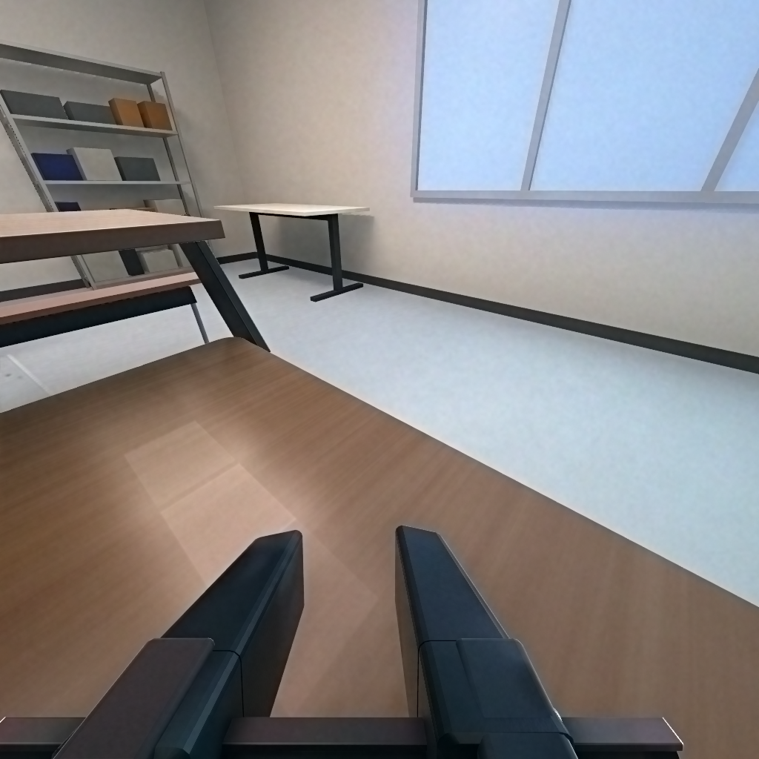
(1) Is point [433, 446] positioned less than 220 millimetres from the arm's fingertips? Answer yes or no.
Solution: Yes
(2) Wrist camera view: which way, up or down, to aim the gripper at point [585, 675]? Answer in a sentence.
Solution: In image space, the end effector points at point [585, 675] after moving down.
(3) Point [462, 523] left of the gripper? Answer yes or no.
Solution: No
(4) left or right for point [585, 675]
Answer in a sentence.
Solution: To reach point [585, 675], the hand has to go right.
(5) How far in front of the end effector tip, along its axis, is point [462, 523] in millimeters? Answer in a sentence.
Solution: In the gripper's forward direction, the gap from the tips to point [462, 523] measures 81 millimetres.
(6) Approach-axis distance from fingertips to point [585, 675], please. (Unit: millimeters) Answer in a sentence.
Solution: Measured along the approach axis, the fingertips are short of point [585, 675] by 26 millimetres.
